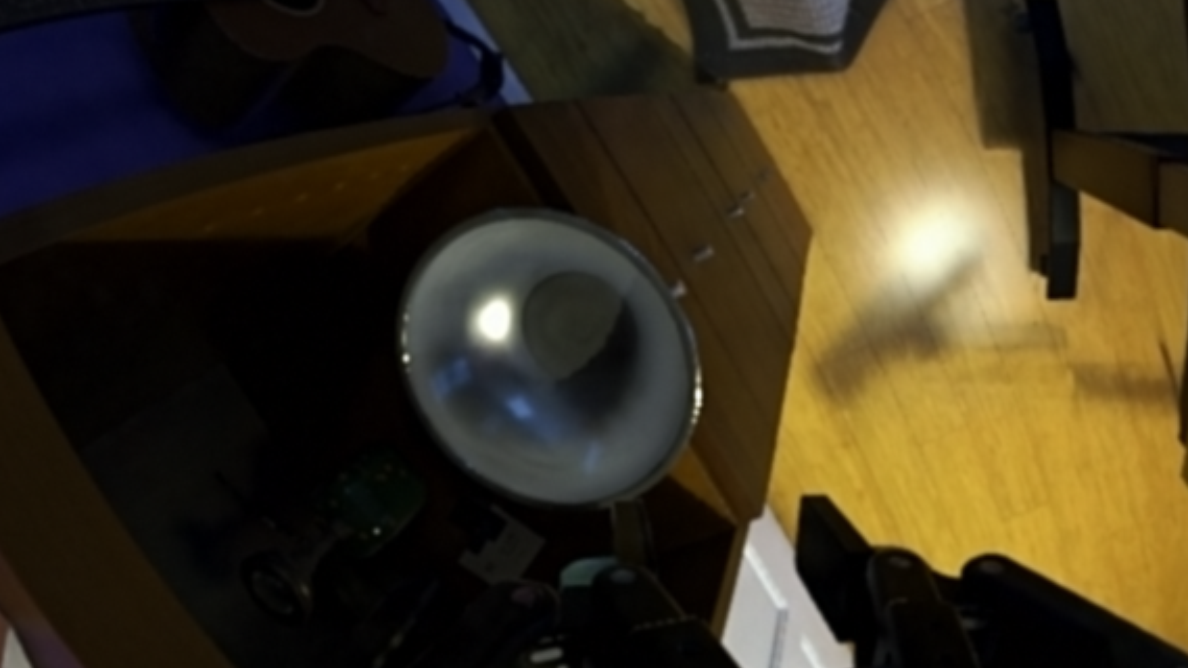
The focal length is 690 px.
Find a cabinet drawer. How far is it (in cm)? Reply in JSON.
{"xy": [687, 145], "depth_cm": 79.0}
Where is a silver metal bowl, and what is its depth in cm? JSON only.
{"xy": [504, 368], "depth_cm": 48.8}
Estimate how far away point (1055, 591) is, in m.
0.108
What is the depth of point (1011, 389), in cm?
144.9
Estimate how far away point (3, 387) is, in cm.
12.3
